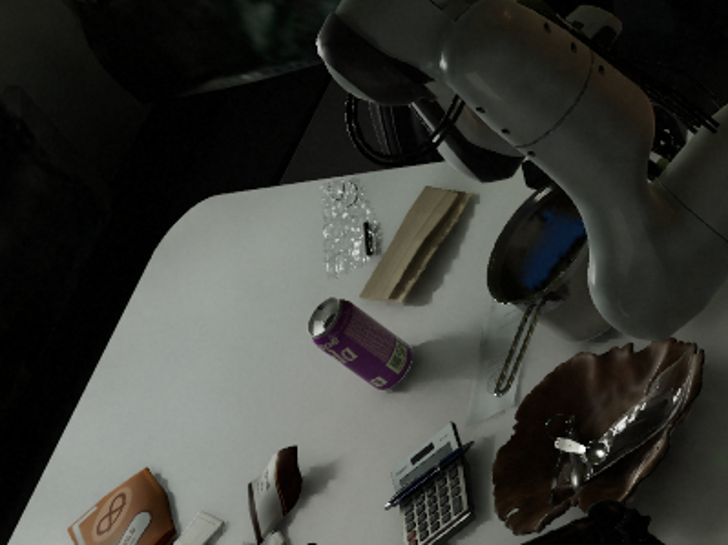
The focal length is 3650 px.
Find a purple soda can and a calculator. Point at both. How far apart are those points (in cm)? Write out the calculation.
Purple soda can: pixel (338, 338), depth ≈ 430.2 cm
Calculator: pixel (436, 502), depth ≈ 412.0 cm
Difference across the image ≈ 21.7 cm
Depth difference = 430.2 − 412.0 = 18.2 cm
Straight-line distance = √(difference across the image² + depth difference²) = √(21.7² + 18.2²) = 28.3 cm
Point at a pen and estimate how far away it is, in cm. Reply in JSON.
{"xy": [396, 498], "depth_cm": 416.1}
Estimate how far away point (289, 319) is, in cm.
464.4
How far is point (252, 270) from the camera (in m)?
4.791
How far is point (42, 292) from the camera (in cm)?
552.6
